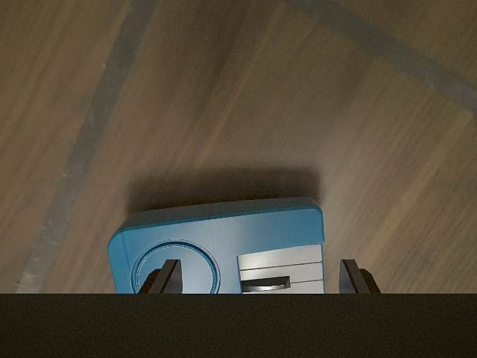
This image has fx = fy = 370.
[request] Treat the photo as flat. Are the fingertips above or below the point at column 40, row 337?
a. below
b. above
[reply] b.
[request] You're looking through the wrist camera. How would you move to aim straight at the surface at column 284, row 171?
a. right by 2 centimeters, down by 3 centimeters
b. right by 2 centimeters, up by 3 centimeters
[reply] b.
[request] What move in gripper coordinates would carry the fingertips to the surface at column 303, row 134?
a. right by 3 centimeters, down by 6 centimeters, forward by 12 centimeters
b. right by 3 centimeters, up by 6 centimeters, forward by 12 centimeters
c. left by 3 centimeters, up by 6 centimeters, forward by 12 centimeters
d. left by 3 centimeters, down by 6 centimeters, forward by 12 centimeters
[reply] b.
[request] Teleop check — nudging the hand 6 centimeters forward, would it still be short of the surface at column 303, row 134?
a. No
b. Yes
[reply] b.
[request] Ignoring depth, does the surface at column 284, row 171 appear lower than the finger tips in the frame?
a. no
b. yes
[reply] a.
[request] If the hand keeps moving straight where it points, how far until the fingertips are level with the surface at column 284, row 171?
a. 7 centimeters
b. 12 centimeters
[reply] b.
